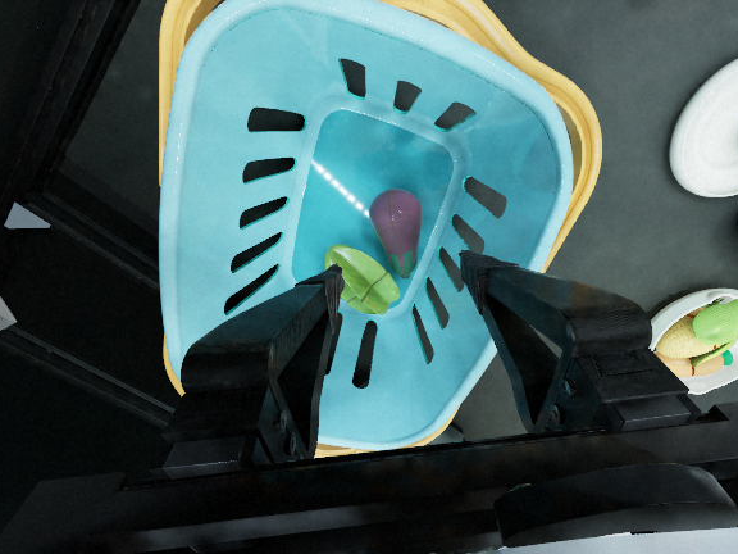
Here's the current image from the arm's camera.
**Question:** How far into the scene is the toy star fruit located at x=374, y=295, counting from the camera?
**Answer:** That's 27.7 centimetres.

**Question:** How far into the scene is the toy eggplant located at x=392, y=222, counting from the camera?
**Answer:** That's 23.8 centimetres.

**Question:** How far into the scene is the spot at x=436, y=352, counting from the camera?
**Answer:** That's 23.8 centimetres.

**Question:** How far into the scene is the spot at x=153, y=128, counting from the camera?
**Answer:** That's 27.3 centimetres.

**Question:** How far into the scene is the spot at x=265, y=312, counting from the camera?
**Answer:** That's 10.0 centimetres.

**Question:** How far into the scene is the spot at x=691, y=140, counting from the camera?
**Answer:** That's 22.7 centimetres.

